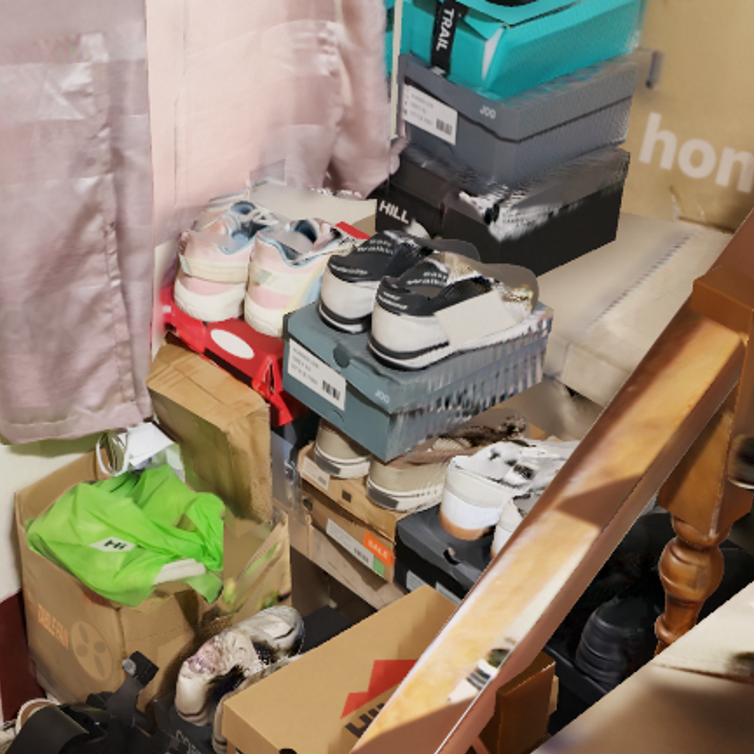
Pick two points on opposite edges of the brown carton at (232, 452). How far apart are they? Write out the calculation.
True size: about 25.6 cm
Edge pixels: (179, 338), (265, 521)
Size in pixels = sqrt((265 - 179)^2 + (521 - 338)^2) = 202 px
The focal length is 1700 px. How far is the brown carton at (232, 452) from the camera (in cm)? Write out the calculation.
Distance = focal length * true size / size in pixels = 1700 * 25.6 / 202 = 215.4 cm
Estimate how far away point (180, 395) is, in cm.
206.1
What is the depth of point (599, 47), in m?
2.213
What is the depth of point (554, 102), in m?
2.140
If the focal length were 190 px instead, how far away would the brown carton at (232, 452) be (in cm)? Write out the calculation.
Distance = focal length * true size / size in pixels = 190 * 25.6 / 202 = 24.1 cm
